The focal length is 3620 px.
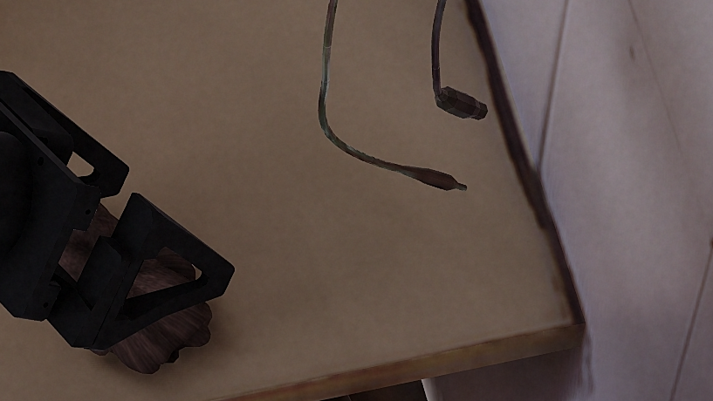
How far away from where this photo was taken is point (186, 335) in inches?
75.34

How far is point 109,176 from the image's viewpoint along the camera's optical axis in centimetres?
163.2

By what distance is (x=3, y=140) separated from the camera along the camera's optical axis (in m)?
1.52

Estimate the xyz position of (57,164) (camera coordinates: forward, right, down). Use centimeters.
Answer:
(151.1, -12.5, -1.5)

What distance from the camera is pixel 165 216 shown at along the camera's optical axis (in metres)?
1.51

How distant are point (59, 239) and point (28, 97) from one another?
0.10 m

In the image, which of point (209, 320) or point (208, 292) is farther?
point (209, 320)

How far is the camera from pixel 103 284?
1511mm

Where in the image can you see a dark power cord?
[460, 109]

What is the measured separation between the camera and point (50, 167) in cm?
151.2

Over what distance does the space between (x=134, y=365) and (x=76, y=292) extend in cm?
39.7

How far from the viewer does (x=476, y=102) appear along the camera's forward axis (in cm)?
171.5

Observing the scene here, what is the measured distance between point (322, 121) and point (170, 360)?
1.085 ft

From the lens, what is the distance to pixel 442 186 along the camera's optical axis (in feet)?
5.64

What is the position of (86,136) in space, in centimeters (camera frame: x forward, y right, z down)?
(161.4, -12.0, -2.9)

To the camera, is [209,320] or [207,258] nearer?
[207,258]
